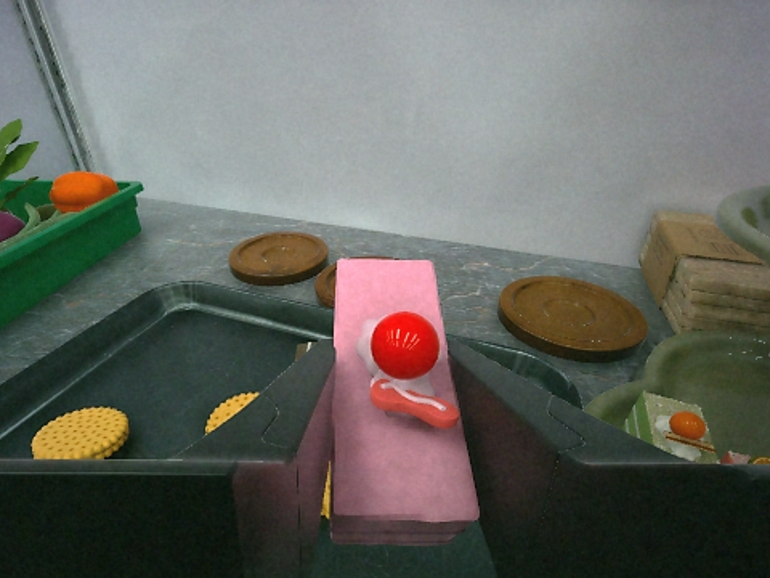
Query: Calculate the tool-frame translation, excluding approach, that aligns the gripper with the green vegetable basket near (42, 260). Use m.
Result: 0.30 meters left, then 0.06 meters down
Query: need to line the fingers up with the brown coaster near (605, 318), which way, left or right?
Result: Right
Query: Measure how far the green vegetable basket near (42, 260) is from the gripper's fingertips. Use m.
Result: 0.42 meters
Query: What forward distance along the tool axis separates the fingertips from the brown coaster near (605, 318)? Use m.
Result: 0.21 meters
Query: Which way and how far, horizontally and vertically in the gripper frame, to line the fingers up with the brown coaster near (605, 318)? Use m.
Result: 0.20 meters right, then 0.09 meters down
